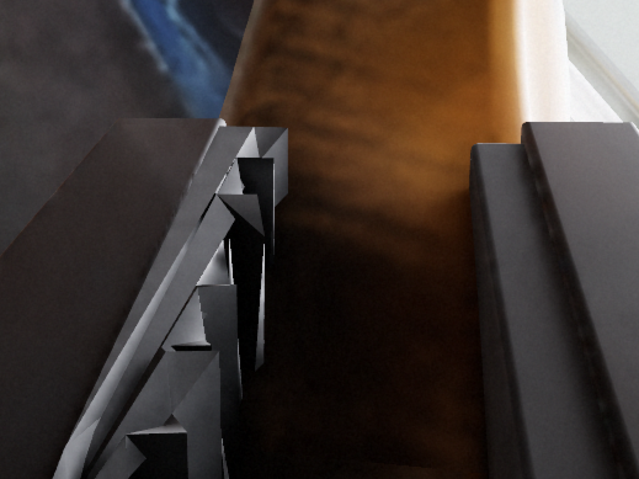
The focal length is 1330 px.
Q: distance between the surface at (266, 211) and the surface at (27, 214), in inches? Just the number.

9.7

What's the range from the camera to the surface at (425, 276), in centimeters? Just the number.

7.0

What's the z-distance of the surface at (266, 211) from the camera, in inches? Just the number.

2.8

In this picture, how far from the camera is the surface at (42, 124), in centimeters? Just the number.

32.2

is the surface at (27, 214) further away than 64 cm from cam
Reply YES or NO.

NO

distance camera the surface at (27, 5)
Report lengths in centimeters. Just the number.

34.1

